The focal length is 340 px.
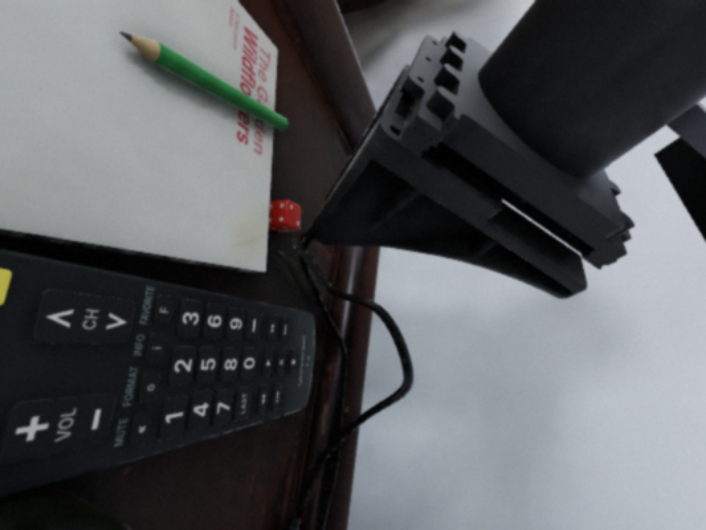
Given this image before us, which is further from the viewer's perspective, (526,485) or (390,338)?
(390,338)

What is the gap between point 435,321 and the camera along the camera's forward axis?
0.968 ft

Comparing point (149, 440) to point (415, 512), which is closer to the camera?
point (149, 440)

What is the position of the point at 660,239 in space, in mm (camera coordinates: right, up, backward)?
(231, 19, -261)

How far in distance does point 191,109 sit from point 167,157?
2.4 centimetres

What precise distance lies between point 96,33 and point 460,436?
11.48 inches

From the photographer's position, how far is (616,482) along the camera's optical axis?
21.4 centimetres

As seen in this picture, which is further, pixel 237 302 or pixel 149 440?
pixel 237 302

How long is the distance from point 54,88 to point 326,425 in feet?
0.701

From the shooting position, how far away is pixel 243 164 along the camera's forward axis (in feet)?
0.517

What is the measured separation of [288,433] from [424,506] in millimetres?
121

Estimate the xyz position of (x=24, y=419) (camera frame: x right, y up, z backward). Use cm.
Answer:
(-6.7, -3.2, -6.9)

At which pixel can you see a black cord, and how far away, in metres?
(395, 396), 0.169 metres

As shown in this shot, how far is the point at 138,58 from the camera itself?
0.111 meters

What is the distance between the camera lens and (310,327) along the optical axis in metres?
0.182

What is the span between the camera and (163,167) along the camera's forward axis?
4.68 inches

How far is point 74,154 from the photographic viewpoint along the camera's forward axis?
9.3 cm

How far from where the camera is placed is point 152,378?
0.095 metres

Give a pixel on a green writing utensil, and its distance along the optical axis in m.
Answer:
(171, 65), 0.117 m
